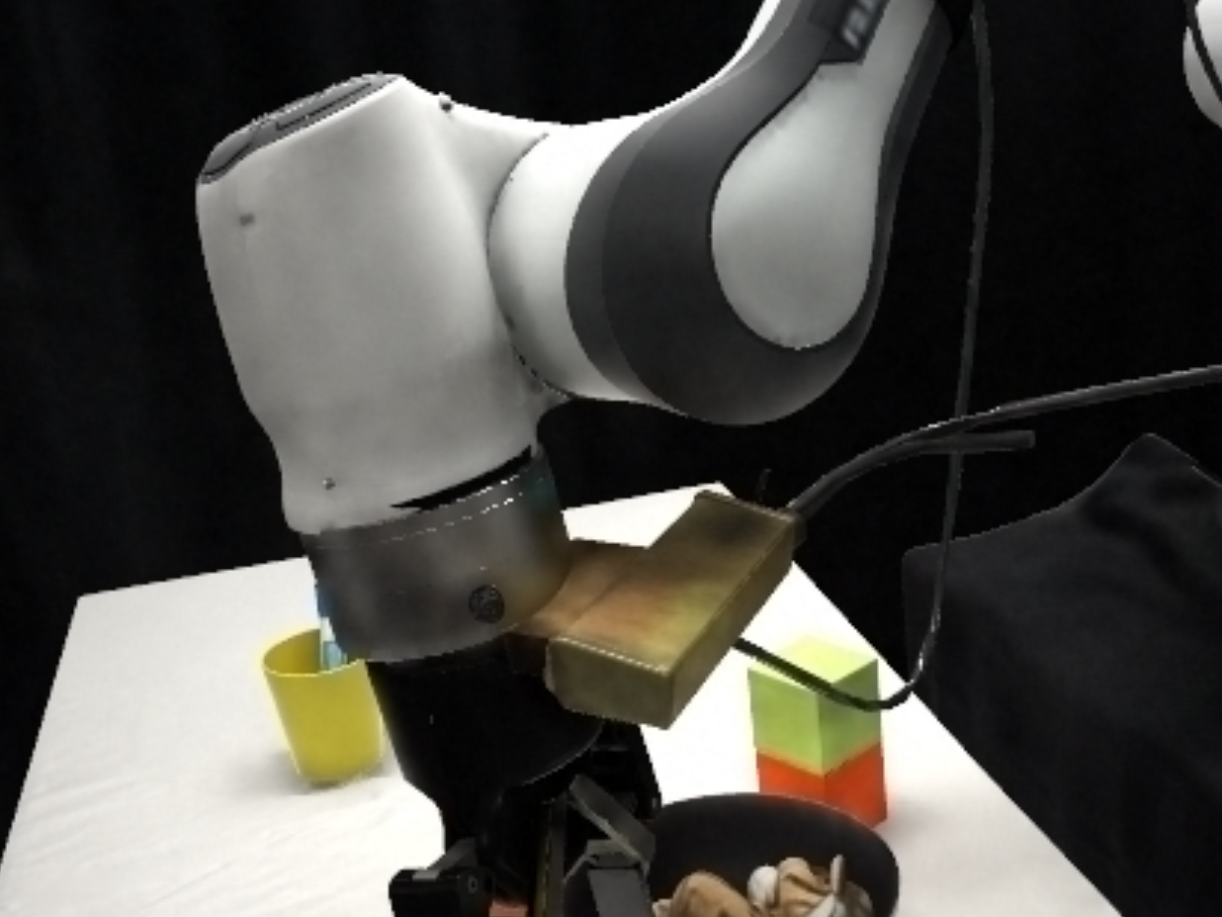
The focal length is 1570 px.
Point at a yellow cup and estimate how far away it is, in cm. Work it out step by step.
Position in the image: (315, 725)
Opposite edges: (302, 632), (350, 777)
Apparent span = sqrt((350 - 302)^2 + (777 - 632)^2) = 153 px
True span: about 10.5 cm
Distance = focal length * true span / apparent span = 1570 * 10.5 / 153 = 107.7 cm
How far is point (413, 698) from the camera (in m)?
0.519
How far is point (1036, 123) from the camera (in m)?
1.747
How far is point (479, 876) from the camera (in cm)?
50.9
